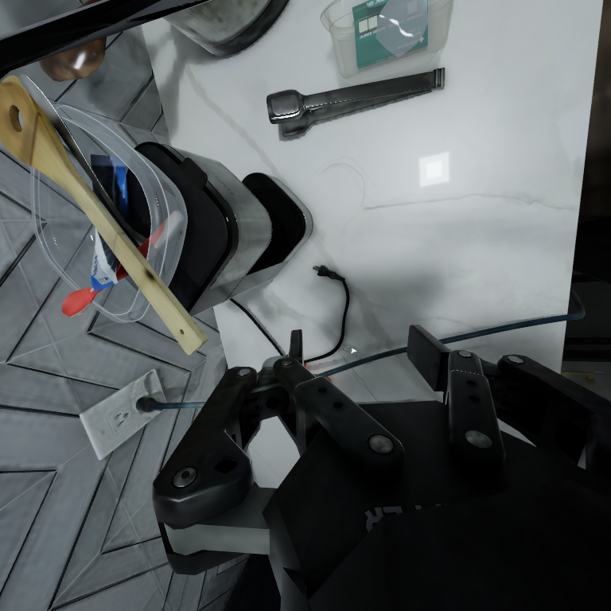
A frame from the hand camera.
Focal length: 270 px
**Question:** How far is the wooden spatula seen at column 49, row 148 from my fingertips? (in mm) Return JSON.
**Answer:** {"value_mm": 291}

**Question:** How far do the fingertips need to slide left or right to match up with the clear lunchbox seen at column 151, row 178? (in mm) Return JSON. Positive means left.
**Answer:** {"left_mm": 145}

**Question:** Say whether the arm needs to shift left or right to align with the steel fork seen at column 58, row 126. Return JSON.
**Answer:** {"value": "left"}

**Question:** What's the distance between the gripper's fingertips and the silver utensil seen at column 284, row 103? (in mm) Return JSON.
**Answer:** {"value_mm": 366}

